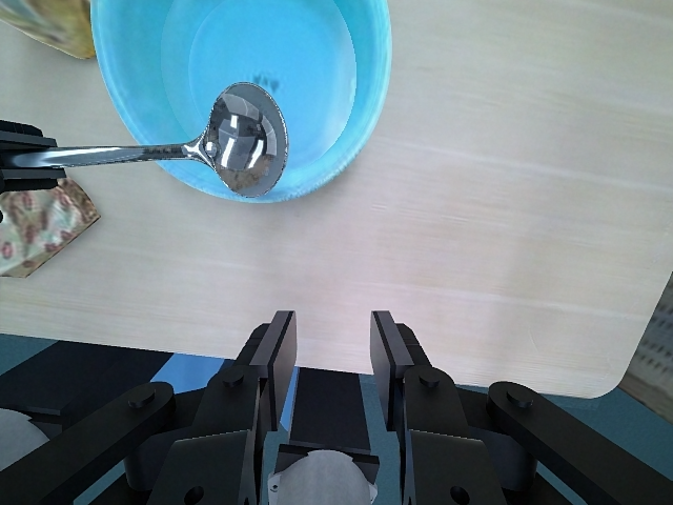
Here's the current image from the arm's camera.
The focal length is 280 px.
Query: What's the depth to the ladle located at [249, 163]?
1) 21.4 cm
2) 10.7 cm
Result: 1
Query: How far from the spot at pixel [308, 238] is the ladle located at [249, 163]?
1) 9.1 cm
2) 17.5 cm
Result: 2
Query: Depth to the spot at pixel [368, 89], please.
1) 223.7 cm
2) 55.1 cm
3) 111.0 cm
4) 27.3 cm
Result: 4
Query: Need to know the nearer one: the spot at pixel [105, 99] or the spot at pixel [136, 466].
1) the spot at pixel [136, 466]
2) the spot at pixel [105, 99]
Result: 1
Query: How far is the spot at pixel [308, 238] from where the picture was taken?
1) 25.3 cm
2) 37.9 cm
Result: 2
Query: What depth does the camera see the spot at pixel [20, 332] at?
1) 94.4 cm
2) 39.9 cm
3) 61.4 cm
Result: 2
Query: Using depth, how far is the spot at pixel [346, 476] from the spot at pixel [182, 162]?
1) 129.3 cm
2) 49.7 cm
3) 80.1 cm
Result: 2
